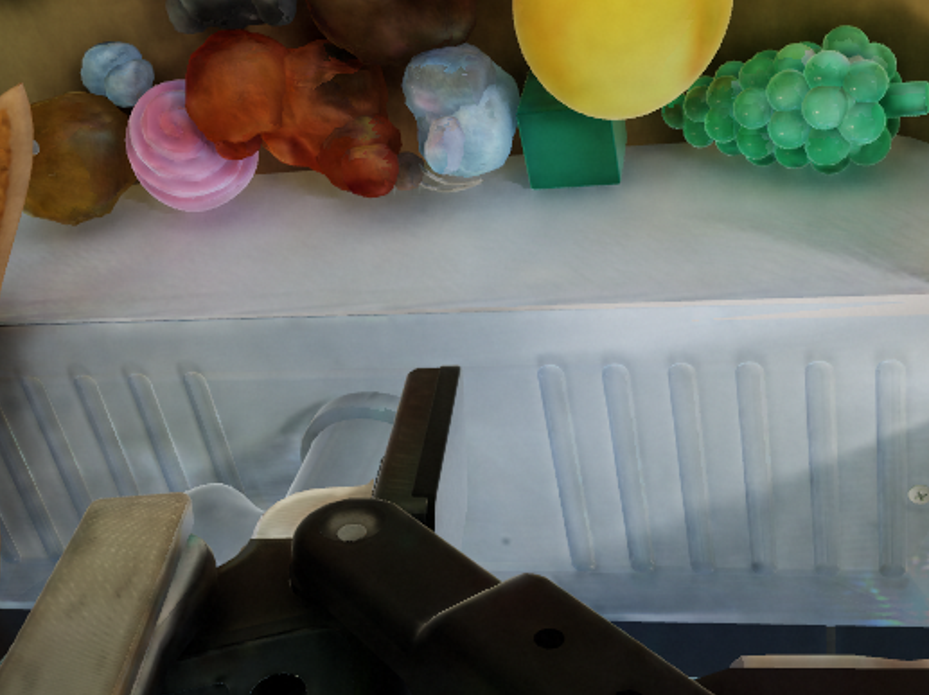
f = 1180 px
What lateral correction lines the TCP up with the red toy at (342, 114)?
Left: 3.9 in

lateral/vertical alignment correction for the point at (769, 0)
Right: 1.4 in, up: 1.0 in

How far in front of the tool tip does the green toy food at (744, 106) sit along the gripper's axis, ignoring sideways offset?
7.6 in

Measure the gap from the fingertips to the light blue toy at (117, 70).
11.7 in

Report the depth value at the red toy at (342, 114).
14.6 in

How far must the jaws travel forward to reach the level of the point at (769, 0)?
8.5 in

